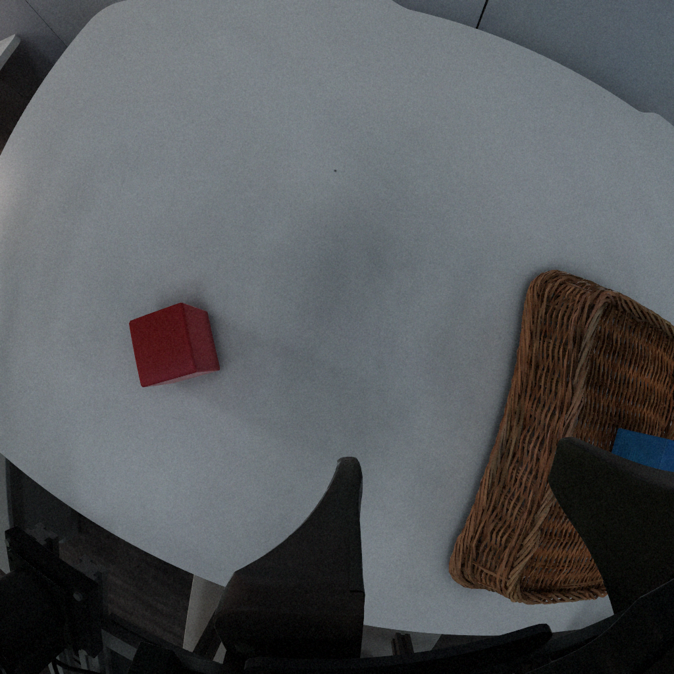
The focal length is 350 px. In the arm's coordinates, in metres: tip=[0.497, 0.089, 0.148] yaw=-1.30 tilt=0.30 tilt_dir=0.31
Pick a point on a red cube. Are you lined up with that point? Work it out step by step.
Red cube: pixel (154, 335)
Going straight down, the gripper lands at: (401, 410)
Offset right in the picture ≈ -0.177 m
Offset up in the picture ≈ 0.055 m
Picture right, in the arm's axes = (cos(yaw), sin(yaw)) = (cos(-1.30), sin(-1.30)) = (0.267, -0.964)
Picture up, in the arm's axes = (-sin(yaw), cos(yaw)) = (0.964, 0.267)
Move = offset right * picture right + offset up * picture up = -0.177 * (0.267, -0.964) + 0.055 * (0.964, 0.267) = (0.006, 0.185) m
New position = tip + move = (0.497, 0.089) + (0.006, 0.185) = (0.503, 0.274) m
Length of the move = sqrt(0.006^2 + 0.185^2) = 0.185 m
Lined up (within 0.02 m)? 0.185 >= 0.02, so no
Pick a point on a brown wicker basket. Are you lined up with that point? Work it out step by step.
Brown wicker basket: pixel (663, 359)
Going straight down, the gripper lands at: (401, 410)
Offset right in the picture ≈ 0.228 m
Offset up in the picture ≈ 0.033 m
Picture right, in the arm's axes = (cos(yaw), sin(yaw)) = (cos(-1.30), sin(-1.30)) = (0.267, -0.964)
Picture up, in the arm's axes = (-sin(yaw), cos(yaw)) = (0.964, 0.267)
Move = offset right * picture right + offset up * picture up = 0.228 * (0.267, -0.964) + 0.033 * (0.964, 0.267) = (0.093, -0.211) m
New position = tip + move = (0.497, 0.089) + (0.093, -0.211) = (0.590, -0.122) m
Length of the move = sqrt(0.093^2 + (-0.211)^2) = 0.231 m
Lined up (within 0.02 m)? 0.231 >= 0.02, so no
